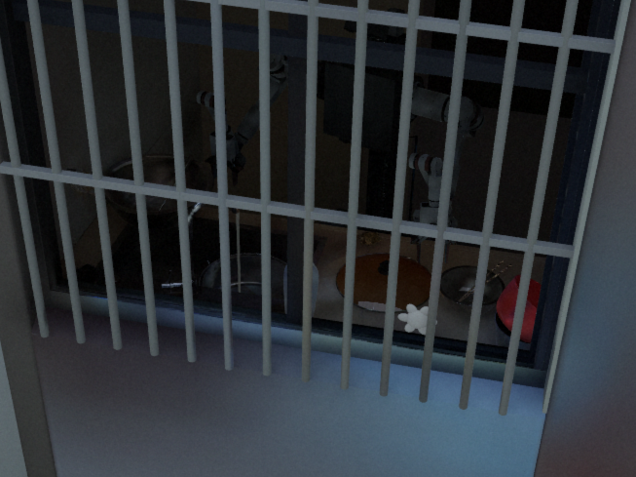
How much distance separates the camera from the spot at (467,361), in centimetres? It's about 255 cm away.
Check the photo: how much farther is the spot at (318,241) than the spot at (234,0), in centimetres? It's 119 cm deeper.
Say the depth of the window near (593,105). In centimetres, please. 218 cm or so.
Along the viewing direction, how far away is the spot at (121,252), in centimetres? Estimated at 332 cm.
